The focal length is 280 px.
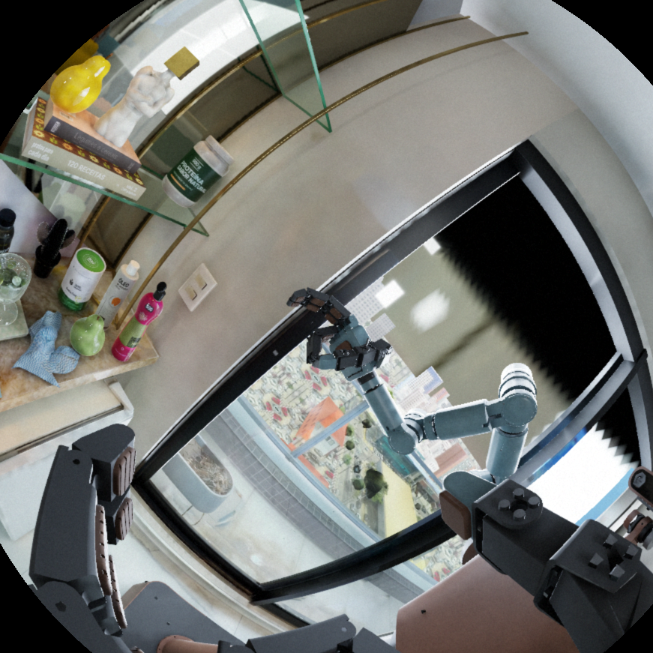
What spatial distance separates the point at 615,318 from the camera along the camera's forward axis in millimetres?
560

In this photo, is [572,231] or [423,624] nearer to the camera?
[423,624]

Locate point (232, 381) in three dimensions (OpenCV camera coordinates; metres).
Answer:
(-0.297, 0.168, 0.825)

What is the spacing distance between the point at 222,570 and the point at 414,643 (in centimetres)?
125.3

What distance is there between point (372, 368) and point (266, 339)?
0.35 m

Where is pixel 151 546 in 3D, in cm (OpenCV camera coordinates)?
(-87.4, 101.9, 83.4)

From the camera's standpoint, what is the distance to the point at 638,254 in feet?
1.54

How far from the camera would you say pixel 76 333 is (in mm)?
461

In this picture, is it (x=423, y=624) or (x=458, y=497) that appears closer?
(x=458, y=497)

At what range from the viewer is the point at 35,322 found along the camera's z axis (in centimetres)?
38.4

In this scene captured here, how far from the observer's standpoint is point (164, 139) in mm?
536

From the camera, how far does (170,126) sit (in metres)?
0.51

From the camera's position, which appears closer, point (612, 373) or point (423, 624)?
point (423, 624)

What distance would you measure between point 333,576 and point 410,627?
2.666 feet

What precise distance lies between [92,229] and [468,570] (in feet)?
3.81

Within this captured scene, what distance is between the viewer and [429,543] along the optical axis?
2.215 ft

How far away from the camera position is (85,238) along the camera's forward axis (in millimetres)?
566
